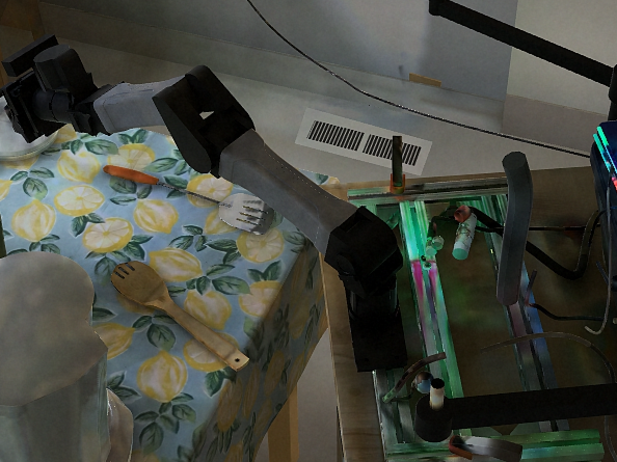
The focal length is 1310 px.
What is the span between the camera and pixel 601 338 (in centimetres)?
181.3

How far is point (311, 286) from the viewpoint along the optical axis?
2124mm

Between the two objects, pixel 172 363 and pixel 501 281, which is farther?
pixel 172 363

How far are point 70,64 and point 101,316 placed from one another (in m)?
0.378

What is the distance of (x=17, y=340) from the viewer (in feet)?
4.938

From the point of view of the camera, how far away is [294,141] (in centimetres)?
333.9

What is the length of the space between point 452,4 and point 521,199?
58.1cm

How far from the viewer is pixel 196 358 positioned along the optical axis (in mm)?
1883

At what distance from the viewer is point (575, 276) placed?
73.44 inches

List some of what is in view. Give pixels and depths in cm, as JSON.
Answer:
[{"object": "slotted wooden spoon", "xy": [144, 284], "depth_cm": 197.6}, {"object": "slotted turner", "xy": [231, 210], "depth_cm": 209.0}]

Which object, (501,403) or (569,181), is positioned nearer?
(501,403)

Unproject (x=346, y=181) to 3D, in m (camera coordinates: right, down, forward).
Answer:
(0.094, -0.123, 3.235)

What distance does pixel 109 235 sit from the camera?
2.058m

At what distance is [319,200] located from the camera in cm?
172.5

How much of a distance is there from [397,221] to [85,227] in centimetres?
49.5

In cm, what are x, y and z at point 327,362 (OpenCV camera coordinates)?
(4.2, 28.7, 283.6)

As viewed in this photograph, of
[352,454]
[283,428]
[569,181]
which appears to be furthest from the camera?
[283,428]

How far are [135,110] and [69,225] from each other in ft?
0.969
